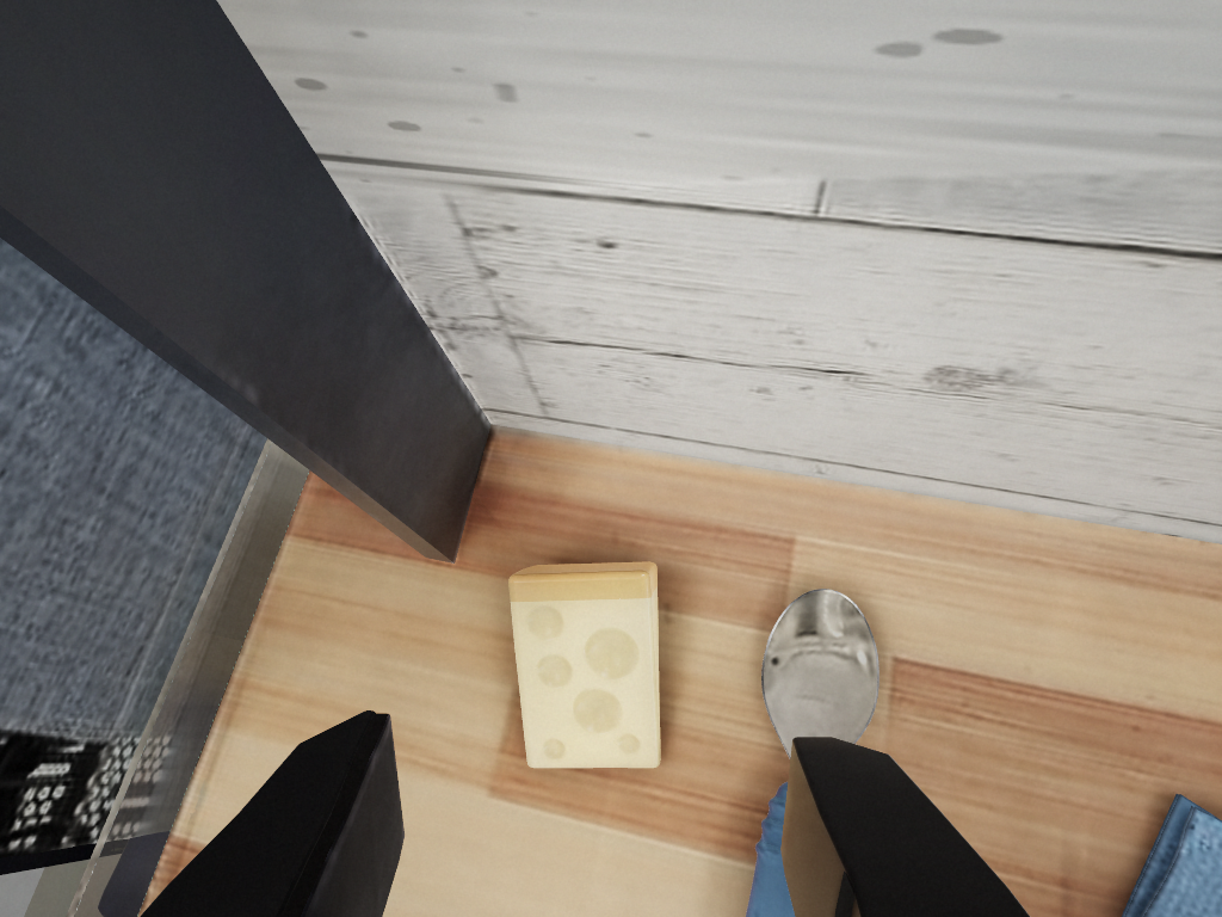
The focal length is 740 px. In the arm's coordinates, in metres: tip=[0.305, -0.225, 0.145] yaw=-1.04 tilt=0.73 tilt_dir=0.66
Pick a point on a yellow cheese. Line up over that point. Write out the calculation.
Yellow cheese: pixel (582, 641)
Going straight down, the gripper lands at: (647, 769)
Error right in the image ≈ -0.015 m
Error up in the image ≈ 0.032 m
Image right, in the arm's axes = (cos(yaw), sin(yaw)) = (cos(-1.04), sin(-1.04)) = (0.506, -0.862)
Image up, in the arm's axes = (-sin(yaw), cos(yaw)) = (0.862, 0.506)
Move = error right × image right + error up × image up = -0.015 × (0.506, -0.862) + 0.032 × (0.862, 0.506) = (0.020, 0.029) m
New position = tip + move = (0.305, -0.225) + (0.020, 0.029) = (0.325, -0.196) m
Distance to move = √(0.020² + 0.029²) = 0.035 m
Lined up already (within 0.02 m)? 0.035 ≥ 0.02, so no
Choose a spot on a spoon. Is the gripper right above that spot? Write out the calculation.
Spoon: pixel (841, 668)
Going straight down, the gripper lands at: (647, 769)
Error right in the image ≈ 0.054 m
Error up in the image ≈ 0.026 m
Image right, in the arm's axes = (cos(yaw), sin(yaw)) = (cos(-1.04), sin(-1.04)) = (0.506, -0.862)
Image up, in the arm's axes = (-sin(yaw), cos(yaw)) = (0.862, 0.506)
Move = error right × image right + error up × image up = 0.054 × (0.506, -0.862) + 0.026 × (0.862, 0.506) = (0.050, -0.033) m
New position = tip + move = (0.305, -0.225) + (0.050, -0.033) = (0.355, -0.258) m
Distance to move = √(0.050² + (-0.033)²) = 0.060 m
Lined up (within 0.02 m)? 0.060 ≥ 0.02, so no
